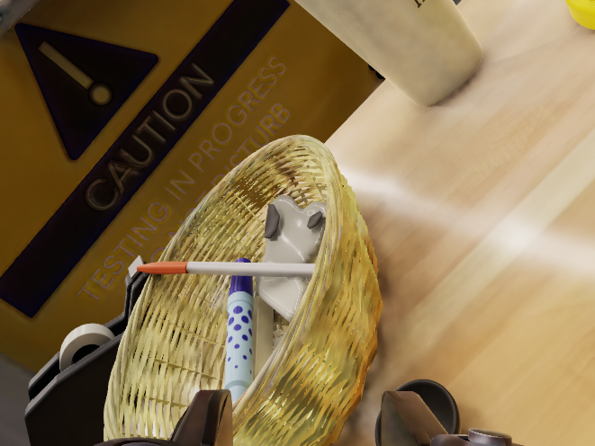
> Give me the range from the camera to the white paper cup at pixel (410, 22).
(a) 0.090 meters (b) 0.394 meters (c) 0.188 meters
(b)
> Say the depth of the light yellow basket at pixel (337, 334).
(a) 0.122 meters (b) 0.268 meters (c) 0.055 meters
(b)
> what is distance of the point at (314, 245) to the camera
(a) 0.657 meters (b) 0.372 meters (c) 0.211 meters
(b)
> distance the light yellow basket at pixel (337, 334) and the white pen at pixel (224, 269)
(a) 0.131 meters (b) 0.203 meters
(a)
